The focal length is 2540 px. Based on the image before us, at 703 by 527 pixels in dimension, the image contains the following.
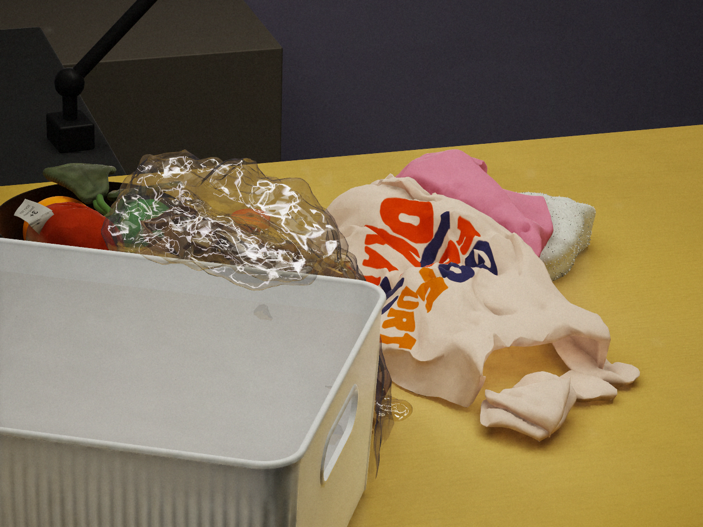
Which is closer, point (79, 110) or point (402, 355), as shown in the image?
point (402, 355)

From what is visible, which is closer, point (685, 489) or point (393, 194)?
point (685, 489)

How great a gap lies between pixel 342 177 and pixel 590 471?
612 millimetres

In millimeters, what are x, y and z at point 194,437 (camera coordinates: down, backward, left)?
(130, -1910, 118)

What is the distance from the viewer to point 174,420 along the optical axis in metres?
1.909

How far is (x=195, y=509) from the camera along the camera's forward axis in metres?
1.610

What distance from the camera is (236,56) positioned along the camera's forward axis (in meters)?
3.680

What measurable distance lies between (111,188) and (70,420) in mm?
368

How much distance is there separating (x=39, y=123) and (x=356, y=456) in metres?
1.068

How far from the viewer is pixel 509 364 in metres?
2.086

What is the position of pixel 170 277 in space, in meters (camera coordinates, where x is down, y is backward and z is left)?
(0.010, -1.870, 0.133)

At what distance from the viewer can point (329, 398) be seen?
1666 millimetres

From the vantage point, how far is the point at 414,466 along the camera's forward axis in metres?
1.921

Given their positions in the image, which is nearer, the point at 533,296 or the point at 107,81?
the point at 533,296

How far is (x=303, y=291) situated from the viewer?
184.9 cm

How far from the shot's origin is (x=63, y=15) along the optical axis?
3.801m

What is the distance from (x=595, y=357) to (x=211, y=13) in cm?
185.6
